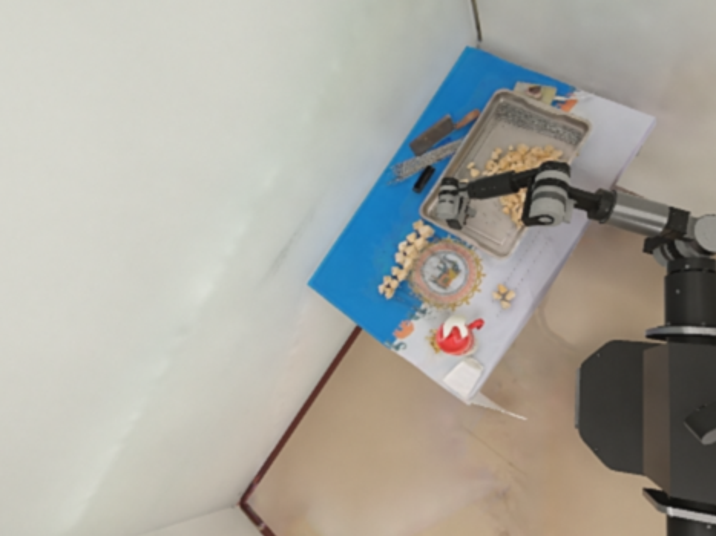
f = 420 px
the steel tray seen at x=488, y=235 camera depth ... 5 feet
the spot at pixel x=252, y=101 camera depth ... 4 feet
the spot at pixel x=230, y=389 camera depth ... 6 feet
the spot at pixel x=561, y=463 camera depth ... 6 feet
